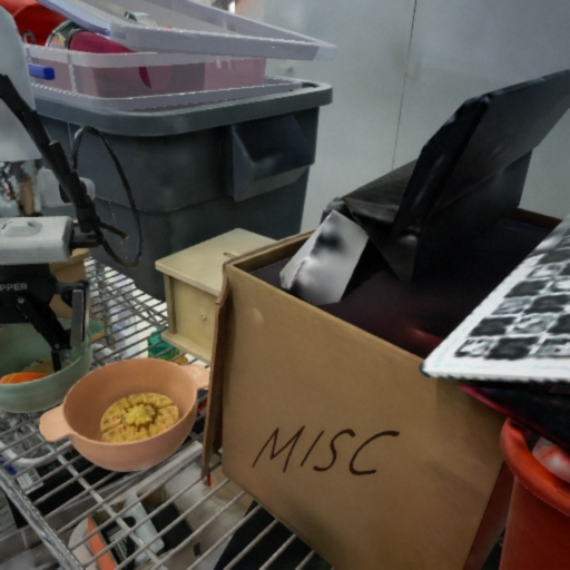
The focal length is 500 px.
Could you estimate how far pixel (505, 480) is from the camera, in mm?
286
Along the viewing direction, how far away is the peach bowl at (86, 414), in mm?
481
Which is nearer in depth, pixel (352, 286) or pixel (444, 351)?
pixel (444, 351)
Give an estimate of the distance between pixel (410, 202) and the peach bowl at (86, 414). Measure in mm.
363
What depth does the camera see pixel (338, 509) at, in mm?
351
Could you estimate how far pixel (365, 314) is from the camera, in mm?
326
What's the 3D distance pixel (338, 509) to pixel (352, 286), in mm?
157
Camera distance of pixel (442, 335), in mm?
310
